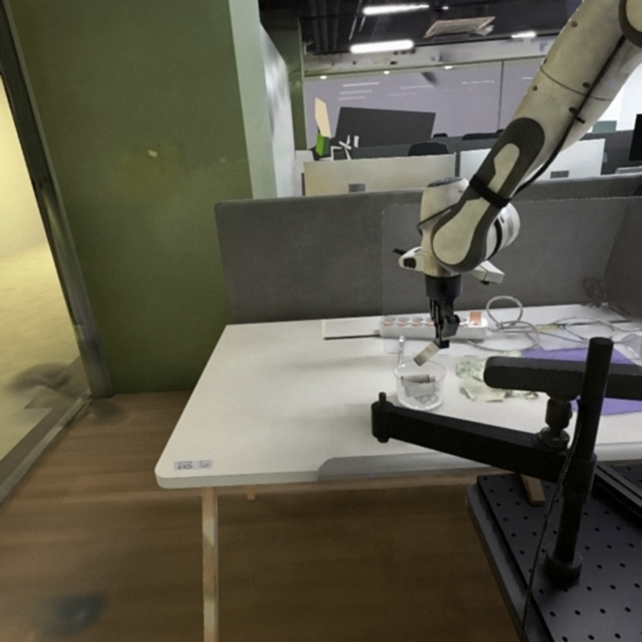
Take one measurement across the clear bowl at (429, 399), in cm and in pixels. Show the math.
True size ≈ 10.3 cm
Edge pixels: (396, 383), (443, 386)
Size in the image = √((443 − 396)² + (386 − 383)²) = 47 px
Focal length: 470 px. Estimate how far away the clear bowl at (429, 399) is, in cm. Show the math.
Depth = focal length × true size ÷ size in the image = 470 × 10.3 ÷ 47 = 103.0 cm
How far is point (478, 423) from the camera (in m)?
0.622
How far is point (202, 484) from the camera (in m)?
0.883
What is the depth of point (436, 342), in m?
1.020
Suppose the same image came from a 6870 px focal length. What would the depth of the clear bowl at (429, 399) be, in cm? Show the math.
Depth = focal length × true size ÷ size in the image = 6870 × 10.3 ÷ 47 = 1505.6 cm
